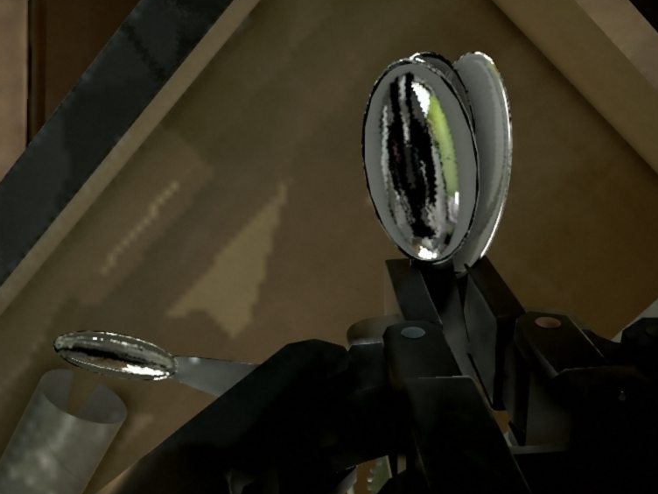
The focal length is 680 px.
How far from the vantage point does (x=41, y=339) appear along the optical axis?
0.363m

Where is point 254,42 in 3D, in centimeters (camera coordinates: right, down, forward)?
(-3.5, -9.5, 31.6)

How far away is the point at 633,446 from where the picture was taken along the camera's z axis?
0.087 m

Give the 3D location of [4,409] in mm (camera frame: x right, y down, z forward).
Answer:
(-179, 90, 377)

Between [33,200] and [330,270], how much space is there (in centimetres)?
17.8

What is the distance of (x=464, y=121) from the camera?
0.142 meters

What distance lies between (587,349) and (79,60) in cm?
104.4

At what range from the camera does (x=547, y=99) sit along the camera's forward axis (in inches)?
13.02

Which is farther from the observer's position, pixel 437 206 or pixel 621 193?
pixel 621 193

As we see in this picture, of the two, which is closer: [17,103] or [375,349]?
[375,349]

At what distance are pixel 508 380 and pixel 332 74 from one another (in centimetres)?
22.1

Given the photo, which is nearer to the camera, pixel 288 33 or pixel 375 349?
pixel 375 349

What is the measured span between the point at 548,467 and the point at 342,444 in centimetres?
4.1

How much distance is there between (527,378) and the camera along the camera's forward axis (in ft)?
0.412

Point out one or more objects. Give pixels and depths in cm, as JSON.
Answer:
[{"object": "whitish cylinder", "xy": [24, 470], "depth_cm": 35.0}, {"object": "steel measuring spoons", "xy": [450, 158], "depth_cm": 15.3}]

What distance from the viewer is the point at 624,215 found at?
353 mm

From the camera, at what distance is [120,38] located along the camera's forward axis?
191 millimetres

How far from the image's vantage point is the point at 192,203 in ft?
1.119
